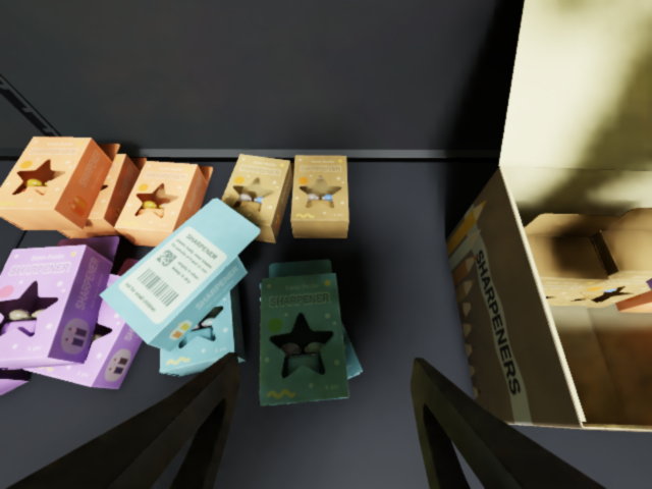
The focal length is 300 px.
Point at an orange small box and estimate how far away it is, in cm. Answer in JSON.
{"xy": [34, 200], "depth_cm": 23.2}
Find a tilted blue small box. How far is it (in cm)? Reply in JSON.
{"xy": [189, 264], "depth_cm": 20.7}
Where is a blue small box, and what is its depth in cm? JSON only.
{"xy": [304, 358], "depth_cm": 18.2}
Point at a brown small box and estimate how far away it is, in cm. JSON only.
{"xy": [311, 175], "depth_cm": 28.5}
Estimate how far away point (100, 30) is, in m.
0.23
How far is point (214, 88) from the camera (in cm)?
27.8
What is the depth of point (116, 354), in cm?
21.7
